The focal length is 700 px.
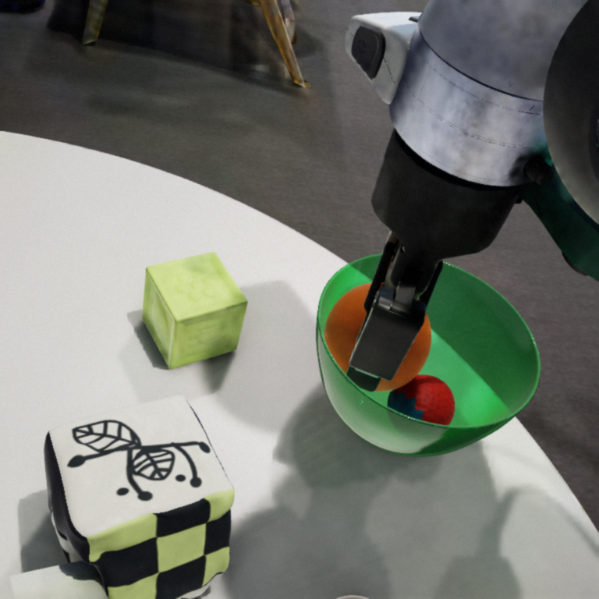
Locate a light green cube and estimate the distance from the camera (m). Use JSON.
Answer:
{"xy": [193, 292], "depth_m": 0.484}

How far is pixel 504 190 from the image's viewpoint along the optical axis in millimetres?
348

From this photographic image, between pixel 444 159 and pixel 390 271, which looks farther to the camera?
pixel 390 271

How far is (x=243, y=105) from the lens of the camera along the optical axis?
7.138ft

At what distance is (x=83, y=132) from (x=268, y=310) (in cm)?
153.0

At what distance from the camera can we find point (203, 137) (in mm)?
2011

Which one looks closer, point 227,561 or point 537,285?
point 227,561

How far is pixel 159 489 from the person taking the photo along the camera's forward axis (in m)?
0.337

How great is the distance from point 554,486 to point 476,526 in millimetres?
75

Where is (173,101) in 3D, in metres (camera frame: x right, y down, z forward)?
(-0.377, -0.595, 2.109)

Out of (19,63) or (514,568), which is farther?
(19,63)

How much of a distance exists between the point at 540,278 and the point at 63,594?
1.750 metres

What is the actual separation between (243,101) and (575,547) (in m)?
1.929

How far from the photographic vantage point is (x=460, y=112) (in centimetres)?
31.3

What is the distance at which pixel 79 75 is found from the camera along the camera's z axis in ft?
6.873

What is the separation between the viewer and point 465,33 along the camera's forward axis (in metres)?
0.297

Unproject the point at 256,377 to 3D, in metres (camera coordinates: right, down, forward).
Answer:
(-0.031, 0.057, 0.512)

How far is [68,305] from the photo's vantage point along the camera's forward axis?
20.54 inches
